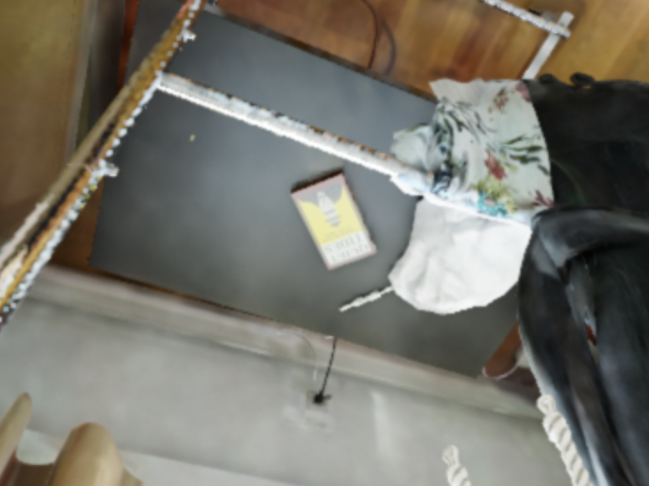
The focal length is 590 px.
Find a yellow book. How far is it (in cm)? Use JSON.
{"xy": [341, 229], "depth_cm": 114.9}
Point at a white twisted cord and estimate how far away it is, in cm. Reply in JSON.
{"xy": [561, 435], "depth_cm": 41.1}
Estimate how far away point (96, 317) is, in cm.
167.1
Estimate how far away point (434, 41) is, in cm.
140.3
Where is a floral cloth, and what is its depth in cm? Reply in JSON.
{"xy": [484, 122], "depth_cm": 75.1}
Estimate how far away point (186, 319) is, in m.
1.759
